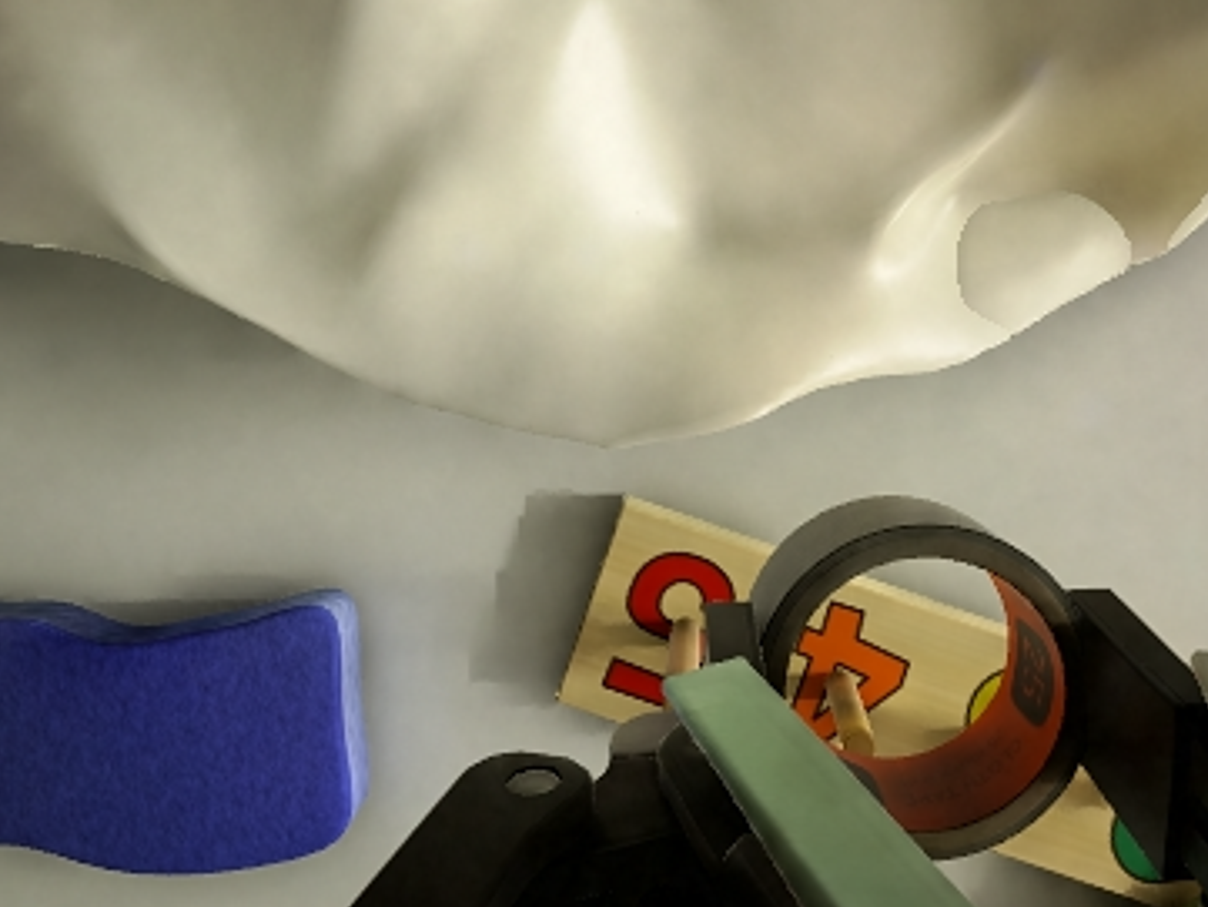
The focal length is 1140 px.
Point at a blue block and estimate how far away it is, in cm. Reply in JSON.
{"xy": [229, 768], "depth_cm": 29.0}
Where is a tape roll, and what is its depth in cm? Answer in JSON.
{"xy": [941, 814], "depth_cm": 15.6}
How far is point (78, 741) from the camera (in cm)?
29.1
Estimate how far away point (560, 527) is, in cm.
29.8
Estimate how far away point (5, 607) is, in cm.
30.0
